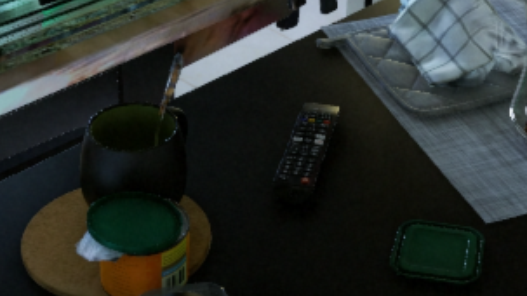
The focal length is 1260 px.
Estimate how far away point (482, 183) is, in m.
1.397
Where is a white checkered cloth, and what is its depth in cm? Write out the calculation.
Location: (451, 51)
Endpoints: (416, 65), (490, 3)
Span in pixels = √((490 - 416)² + (65 - 3)²) = 97 px
Real span ≈ 12.1 cm
Distance = focal length × real span / span in pixels = 1260 × 12.1 / 97 = 157.2 cm
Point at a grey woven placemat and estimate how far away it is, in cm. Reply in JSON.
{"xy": [494, 183], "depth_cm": 139.9}
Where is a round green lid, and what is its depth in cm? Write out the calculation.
Location: (138, 211)
Endpoints: (87, 222), (182, 222)
Span in pixels = 182 - 87 = 95 px
Real span ≈ 8.7 cm
Distance = focal length × real span / span in pixels = 1260 × 8.7 / 95 = 115.4 cm
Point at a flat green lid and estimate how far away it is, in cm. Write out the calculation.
Location: (447, 248)
Endpoints: (393, 246), (483, 259)
Span in pixels = √((483 - 393)² + (259 - 246)²) = 91 px
Real span ≈ 9.2 cm
Distance = focal length × real span / span in pixels = 1260 × 9.2 / 91 = 127.4 cm
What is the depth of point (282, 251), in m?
1.274
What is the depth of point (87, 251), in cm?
115.3
